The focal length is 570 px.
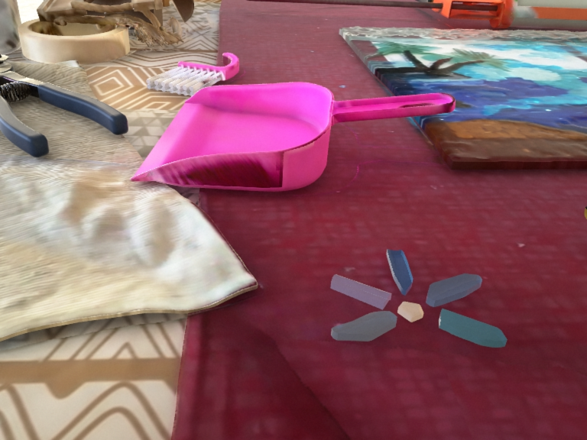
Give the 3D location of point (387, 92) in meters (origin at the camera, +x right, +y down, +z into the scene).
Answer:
(0.083, -0.112, 0.499)

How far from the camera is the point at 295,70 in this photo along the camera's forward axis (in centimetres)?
54.0

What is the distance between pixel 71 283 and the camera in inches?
9.57

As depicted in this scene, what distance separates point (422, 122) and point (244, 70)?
19.1cm

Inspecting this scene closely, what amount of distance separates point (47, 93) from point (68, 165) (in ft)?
0.353

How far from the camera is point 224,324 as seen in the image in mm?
230

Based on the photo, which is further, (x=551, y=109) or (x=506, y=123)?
(x=551, y=109)

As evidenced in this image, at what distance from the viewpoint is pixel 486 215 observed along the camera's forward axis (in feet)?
1.042

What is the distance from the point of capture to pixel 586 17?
72.7 cm

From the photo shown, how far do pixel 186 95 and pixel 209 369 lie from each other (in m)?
0.303

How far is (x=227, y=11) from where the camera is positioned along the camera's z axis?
0.758 metres

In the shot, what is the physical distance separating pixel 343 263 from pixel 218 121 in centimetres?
18.4

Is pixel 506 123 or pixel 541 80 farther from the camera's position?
pixel 541 80

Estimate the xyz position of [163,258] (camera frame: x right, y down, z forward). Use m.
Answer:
(-0.060, 0.018, 0.263)

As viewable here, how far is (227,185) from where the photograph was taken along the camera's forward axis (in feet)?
1.056

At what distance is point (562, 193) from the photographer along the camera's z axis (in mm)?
346

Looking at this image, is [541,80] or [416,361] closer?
[416,361]
